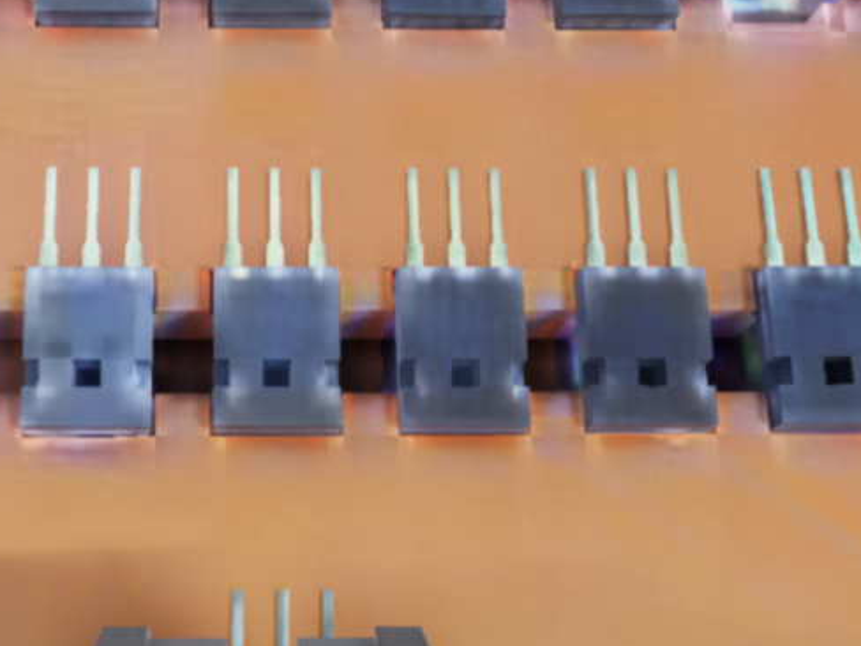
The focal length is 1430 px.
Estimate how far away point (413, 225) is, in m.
0.19
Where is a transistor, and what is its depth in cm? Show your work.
Location: (443, 330)
Endpoints: (456, 167), (465, 433)
Apparent size = √((465 - 456)² + (433 - 167)²) = 266 px
Actual size ≈ 3.6 cm
Depth = focal length · actual size / apparent size = 1430 · 3.6 / 266 = 19.4 cm
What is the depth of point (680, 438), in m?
0.18
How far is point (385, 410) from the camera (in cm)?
18.1
